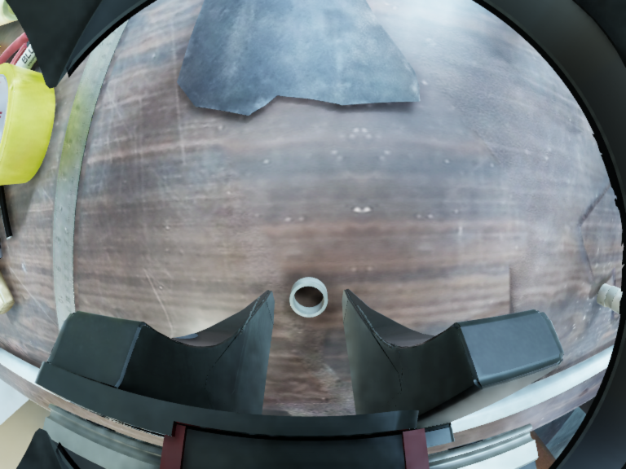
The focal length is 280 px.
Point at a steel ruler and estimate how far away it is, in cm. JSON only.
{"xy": [65, 225], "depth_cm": 15.0}
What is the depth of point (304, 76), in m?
0.13
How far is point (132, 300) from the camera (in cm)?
16.2
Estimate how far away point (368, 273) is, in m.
0.16
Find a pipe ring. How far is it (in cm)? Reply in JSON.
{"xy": [305, 311], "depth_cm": 15.3}
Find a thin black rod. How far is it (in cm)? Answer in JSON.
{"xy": [3, 210], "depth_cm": 14.4}
